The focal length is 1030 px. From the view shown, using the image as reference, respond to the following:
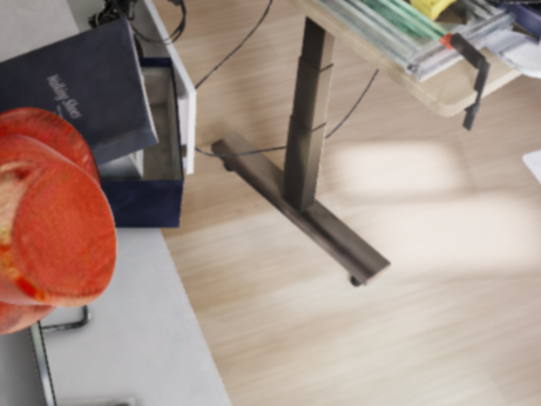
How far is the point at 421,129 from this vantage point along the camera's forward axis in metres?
2.830

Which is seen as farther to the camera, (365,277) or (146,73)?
(365,277)

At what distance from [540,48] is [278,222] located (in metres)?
0.866

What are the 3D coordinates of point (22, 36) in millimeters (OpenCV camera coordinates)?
(-491, -329, 2028)

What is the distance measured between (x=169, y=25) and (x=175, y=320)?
1.602 meters

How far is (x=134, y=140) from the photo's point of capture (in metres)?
1.595

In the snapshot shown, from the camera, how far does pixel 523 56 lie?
1.912m

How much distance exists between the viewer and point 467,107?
1882 mm

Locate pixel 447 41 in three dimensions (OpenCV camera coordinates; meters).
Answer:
(0.321, -0.292, 1.870)

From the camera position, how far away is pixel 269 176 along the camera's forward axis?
8.382ft

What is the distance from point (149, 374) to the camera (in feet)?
5.064

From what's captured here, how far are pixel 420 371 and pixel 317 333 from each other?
24.4 cm

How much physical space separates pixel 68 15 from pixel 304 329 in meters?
0.873

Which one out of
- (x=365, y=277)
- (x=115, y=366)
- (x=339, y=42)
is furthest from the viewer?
(x=339, y=42)

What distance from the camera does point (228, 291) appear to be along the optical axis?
2413 millimetres

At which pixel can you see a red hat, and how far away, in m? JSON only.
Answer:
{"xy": [11, 262], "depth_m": 0.954}

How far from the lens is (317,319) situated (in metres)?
2.381

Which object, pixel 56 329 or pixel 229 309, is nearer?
pixel 56 329
